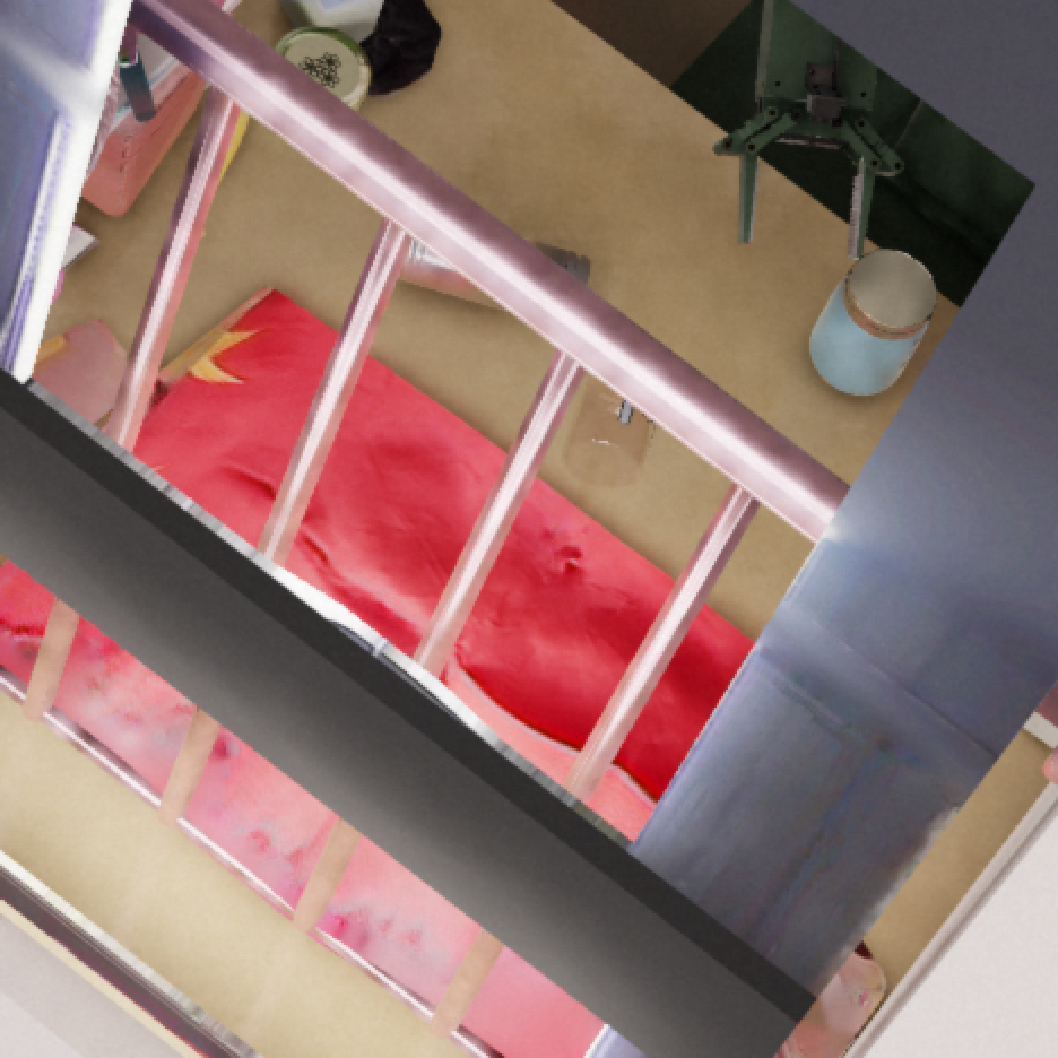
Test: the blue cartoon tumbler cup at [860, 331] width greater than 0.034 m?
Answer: Yes
